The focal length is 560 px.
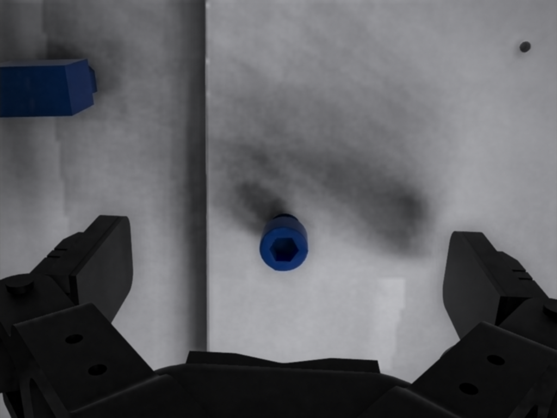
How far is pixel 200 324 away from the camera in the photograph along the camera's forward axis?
188 millimetres

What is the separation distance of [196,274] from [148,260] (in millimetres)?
16

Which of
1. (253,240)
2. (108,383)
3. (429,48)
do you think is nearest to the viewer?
(108,383)

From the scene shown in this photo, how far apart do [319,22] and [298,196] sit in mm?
47

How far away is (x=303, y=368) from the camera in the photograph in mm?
88

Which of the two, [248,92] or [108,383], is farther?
[248,92]

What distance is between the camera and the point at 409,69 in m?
0.14

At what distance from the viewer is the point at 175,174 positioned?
0.17 metres

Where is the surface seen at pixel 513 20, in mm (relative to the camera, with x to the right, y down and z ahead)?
(58, -47, 139)

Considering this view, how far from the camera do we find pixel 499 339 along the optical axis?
85mm

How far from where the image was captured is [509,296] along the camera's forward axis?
0.11m

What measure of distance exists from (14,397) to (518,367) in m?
0.09

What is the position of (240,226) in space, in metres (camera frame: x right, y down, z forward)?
(-0.011, 0.005, 0.160)

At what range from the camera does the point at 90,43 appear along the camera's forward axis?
0.514 ft

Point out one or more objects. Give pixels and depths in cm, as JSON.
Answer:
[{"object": "small blue cylinder", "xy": [291, 246], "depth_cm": 15.1}]

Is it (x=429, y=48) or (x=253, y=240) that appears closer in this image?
(x=429, y=48)

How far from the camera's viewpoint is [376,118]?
14.8 centimetres

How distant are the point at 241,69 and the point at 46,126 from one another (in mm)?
64
